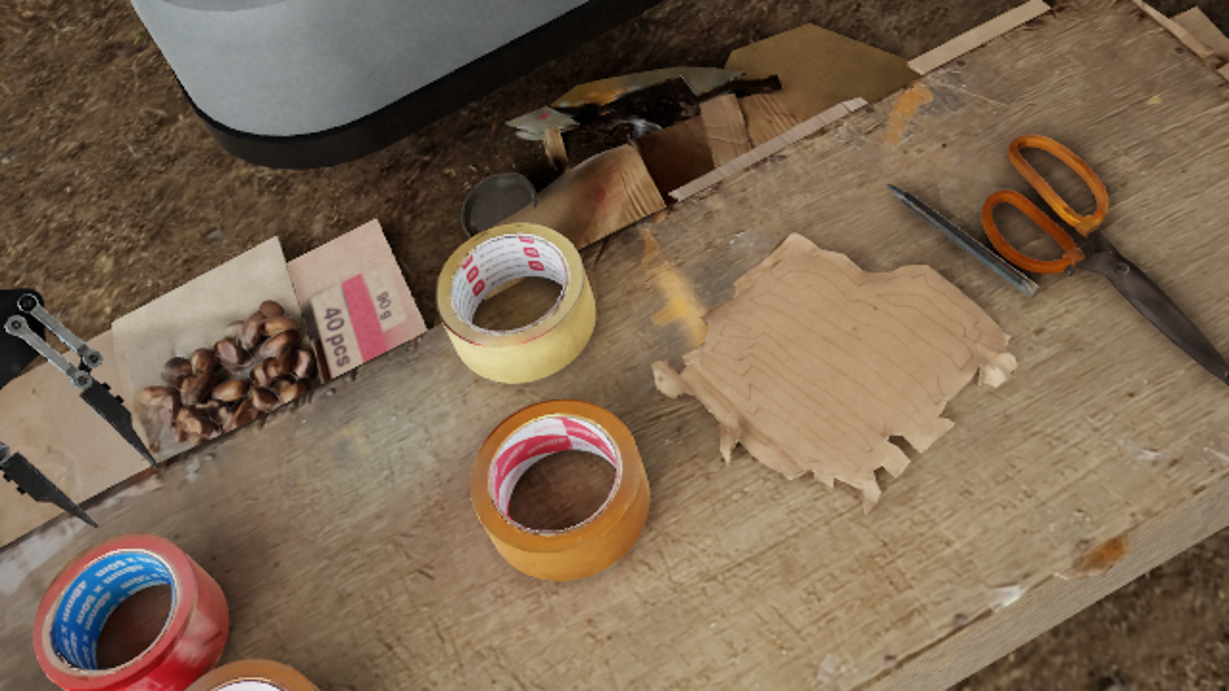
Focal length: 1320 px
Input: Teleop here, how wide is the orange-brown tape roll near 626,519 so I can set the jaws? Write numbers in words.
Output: One hundred two millimetres.
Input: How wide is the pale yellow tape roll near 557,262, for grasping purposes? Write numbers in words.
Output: Ninety-eight millimetres.
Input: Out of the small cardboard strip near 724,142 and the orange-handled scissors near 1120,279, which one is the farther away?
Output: The small cardboard strip.
